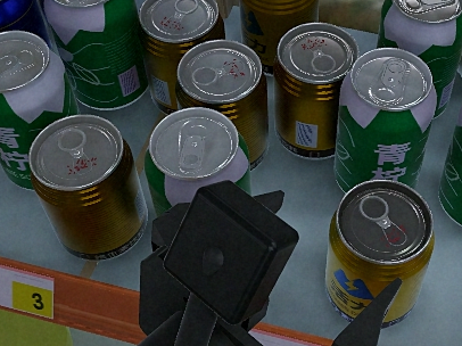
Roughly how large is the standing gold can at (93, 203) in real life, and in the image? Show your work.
Real span ≈ 10.6 cm
Edges: (64, 117), (112, 259)
Span in pixels = √((112 - 64)² + (259 - 117)²) = 150 px
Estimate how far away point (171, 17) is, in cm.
56.3
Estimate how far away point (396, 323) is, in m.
0.505
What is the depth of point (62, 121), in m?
0.497
